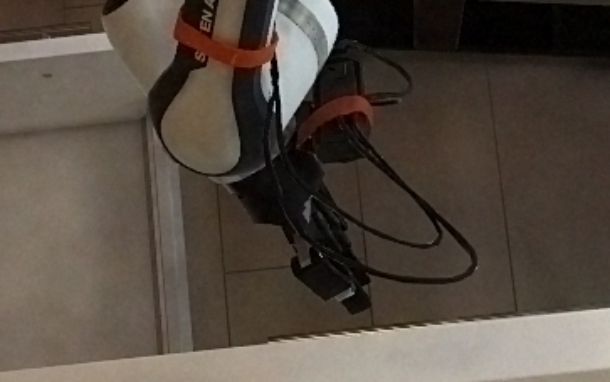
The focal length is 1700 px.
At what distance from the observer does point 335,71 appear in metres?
1.430

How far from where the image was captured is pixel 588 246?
91.71 inches

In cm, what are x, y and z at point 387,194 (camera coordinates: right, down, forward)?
(11.5, 0.5, 237.0)

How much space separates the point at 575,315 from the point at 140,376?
365mm

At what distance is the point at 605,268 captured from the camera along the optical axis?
231.9cm

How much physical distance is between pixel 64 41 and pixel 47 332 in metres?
0.303

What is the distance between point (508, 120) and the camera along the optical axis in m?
2.387

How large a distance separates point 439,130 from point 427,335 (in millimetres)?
1009

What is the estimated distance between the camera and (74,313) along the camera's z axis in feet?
5.579

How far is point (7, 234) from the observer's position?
1729mm

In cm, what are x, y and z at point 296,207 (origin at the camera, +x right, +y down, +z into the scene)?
(-0.7, 1.4, 140.8)

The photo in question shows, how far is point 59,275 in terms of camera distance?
1713mm

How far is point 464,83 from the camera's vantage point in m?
2.406

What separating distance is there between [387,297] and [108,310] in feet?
2.306

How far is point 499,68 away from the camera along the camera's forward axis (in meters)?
2.409

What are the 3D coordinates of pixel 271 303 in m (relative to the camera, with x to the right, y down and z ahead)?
(-0.046, 0.155, 2.339)

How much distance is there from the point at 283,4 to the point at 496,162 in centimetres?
114.0
